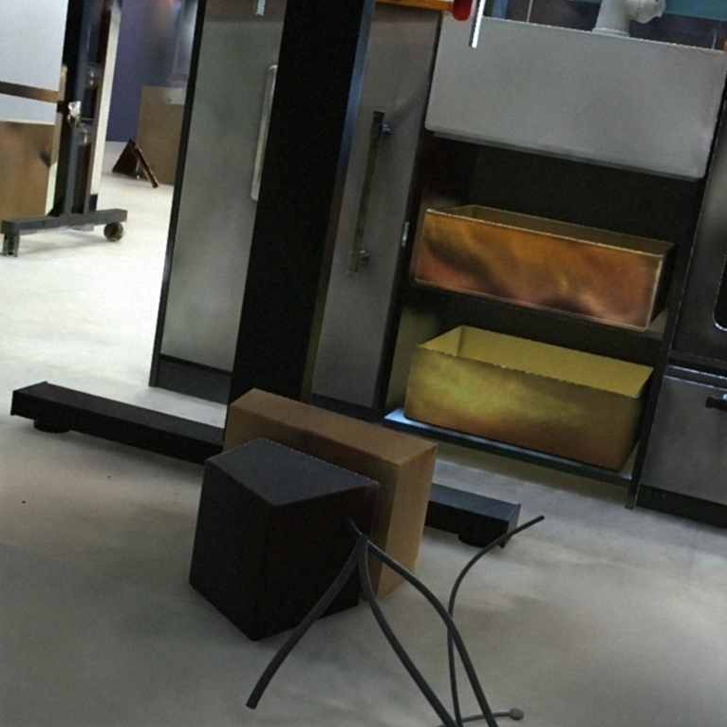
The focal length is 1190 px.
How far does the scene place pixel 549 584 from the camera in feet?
3.93

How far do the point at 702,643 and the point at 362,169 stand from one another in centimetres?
72.7

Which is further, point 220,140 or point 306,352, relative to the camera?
point 220,140

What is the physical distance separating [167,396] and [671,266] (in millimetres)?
705

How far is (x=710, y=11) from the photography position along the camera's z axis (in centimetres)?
158.5

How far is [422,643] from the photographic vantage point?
1018 millimetres

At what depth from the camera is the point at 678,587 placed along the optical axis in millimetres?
1249

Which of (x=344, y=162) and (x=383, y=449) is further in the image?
(x=344, y=162)

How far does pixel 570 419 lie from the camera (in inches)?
59.10

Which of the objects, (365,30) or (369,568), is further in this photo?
(365,30)

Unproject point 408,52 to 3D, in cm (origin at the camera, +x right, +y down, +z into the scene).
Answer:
(5.6, -38.5, 148.0)

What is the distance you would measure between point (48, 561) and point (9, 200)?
192.7cm

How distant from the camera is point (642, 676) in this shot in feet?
3.36

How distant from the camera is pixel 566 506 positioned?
4.783 feet

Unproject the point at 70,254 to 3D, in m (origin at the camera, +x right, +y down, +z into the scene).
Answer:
(-0.659, -0.245, 2.688)

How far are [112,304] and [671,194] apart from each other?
41.73 inches

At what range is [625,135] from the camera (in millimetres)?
1405
